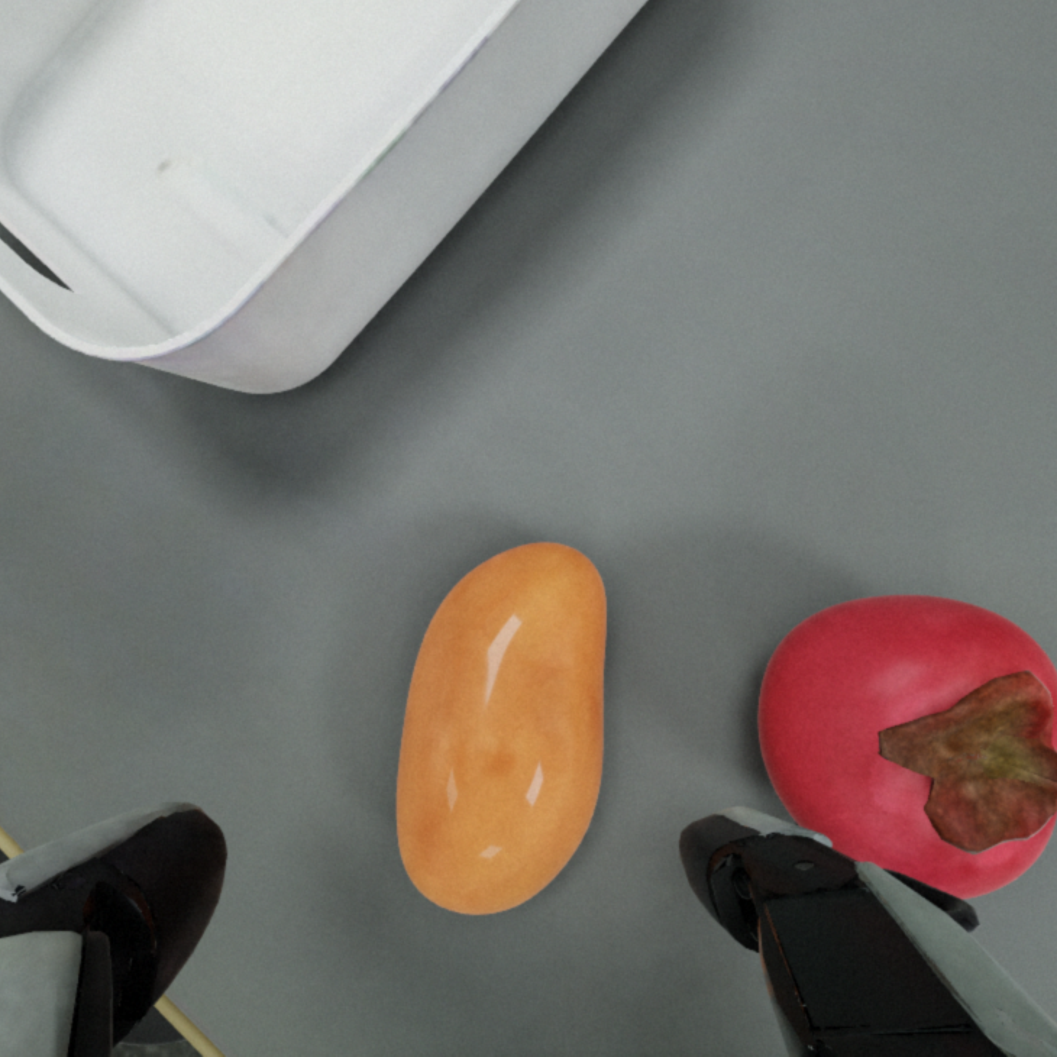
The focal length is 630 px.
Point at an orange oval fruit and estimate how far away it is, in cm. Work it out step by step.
Position in the image: (526, 714)
Edges: (496, 912), (505, 550)
Apparent size = √((505 − 496)² + (912 − 550)²) = 362 px
Physical size ≈ 10.8 cm
Depth = focal length × physical size / apparent size = 630 × 10.8 / 362 = 18.8 cm
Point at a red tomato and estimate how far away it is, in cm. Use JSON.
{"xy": [947, 720], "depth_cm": 15.6}
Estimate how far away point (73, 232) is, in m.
0.27
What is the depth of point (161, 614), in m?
0.26
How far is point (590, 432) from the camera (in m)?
0.24
